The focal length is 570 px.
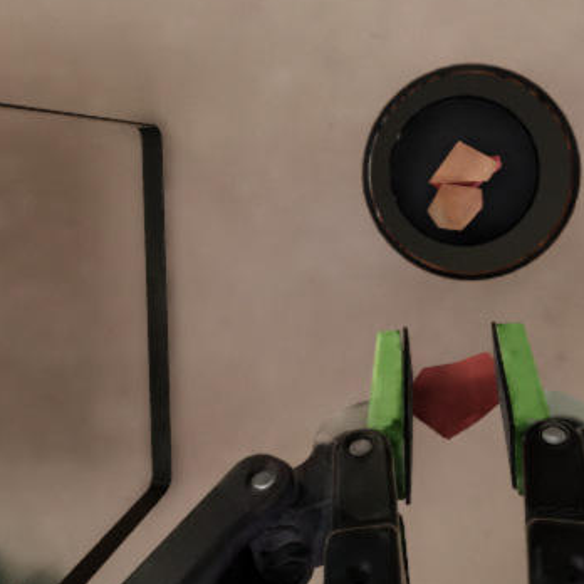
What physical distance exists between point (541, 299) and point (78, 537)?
0.304 metres

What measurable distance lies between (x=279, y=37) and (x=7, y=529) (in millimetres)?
332

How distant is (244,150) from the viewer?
1.034 ft

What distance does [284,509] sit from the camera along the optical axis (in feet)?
0.382

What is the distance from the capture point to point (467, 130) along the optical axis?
0.909ft

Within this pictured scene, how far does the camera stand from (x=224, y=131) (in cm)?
31.6

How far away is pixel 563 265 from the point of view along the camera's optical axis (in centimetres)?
28.2

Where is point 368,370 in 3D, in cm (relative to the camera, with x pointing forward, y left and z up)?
(32.3, -4.5, -4.0)

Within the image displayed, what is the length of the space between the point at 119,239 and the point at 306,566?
0.257 m

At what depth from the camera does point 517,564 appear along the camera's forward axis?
0.325 metres

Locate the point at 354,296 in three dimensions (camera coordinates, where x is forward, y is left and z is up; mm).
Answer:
(316, -37, 0)

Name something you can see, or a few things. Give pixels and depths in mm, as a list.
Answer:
- black pen holder (475, 113): 274 mm
- light orange paper scrap (457, 202): 278 mm
- peach paper scrap (469, 158): 274 mm
- red paper scrap (450, 395): 158 mm

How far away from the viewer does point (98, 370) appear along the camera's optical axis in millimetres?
367

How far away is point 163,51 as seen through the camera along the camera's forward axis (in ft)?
1.034
